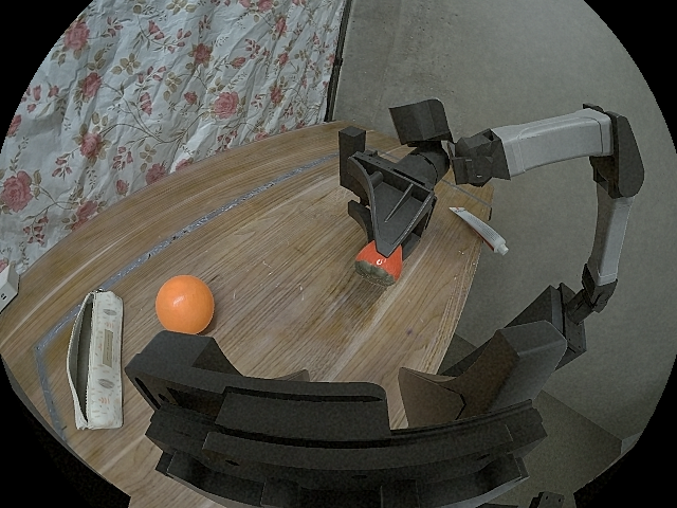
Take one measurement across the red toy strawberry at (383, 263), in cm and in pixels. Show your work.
True span ≈ 4.1 cm
Endpoints: (355, 259), (401, 267)
Span in pixels = √((401 − 355)² + (267 − 259)²) = 47 px
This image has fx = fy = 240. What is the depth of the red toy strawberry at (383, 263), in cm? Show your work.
Depth = focal length × true span ÷ span in pixels = 240 × 4.1 ÷ 47 = 20.9 cm
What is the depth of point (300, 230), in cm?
43.3
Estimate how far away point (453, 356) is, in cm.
119.8
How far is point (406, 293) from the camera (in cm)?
36.7
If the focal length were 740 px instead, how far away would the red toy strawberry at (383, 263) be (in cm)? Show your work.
Depth = focal length × true span ÷ span in pixels = 740 × 4.1 ÷ 47 = 64.6 cm
